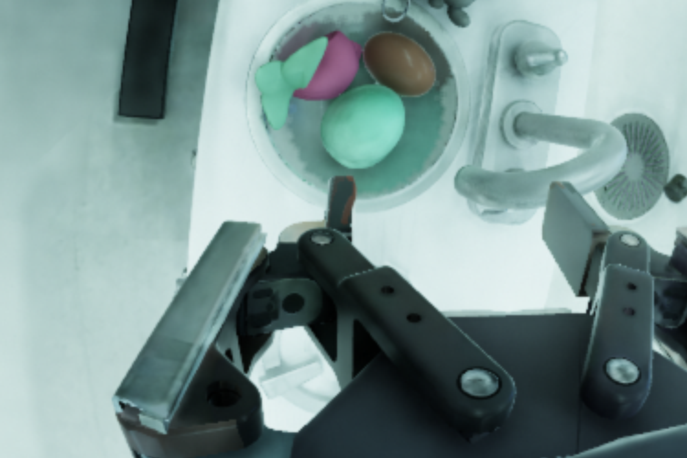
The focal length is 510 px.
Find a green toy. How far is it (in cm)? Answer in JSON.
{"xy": [359, 129], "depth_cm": 35.1}
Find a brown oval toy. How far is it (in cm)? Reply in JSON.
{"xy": [400, 66], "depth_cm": 35.9}
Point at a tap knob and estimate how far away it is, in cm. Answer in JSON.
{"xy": [537, 61], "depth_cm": 31.8}
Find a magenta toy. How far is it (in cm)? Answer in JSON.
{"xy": [301, 74], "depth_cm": 33.6}
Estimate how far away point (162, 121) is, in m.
0.74
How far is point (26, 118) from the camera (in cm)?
68.4
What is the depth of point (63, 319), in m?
0.76
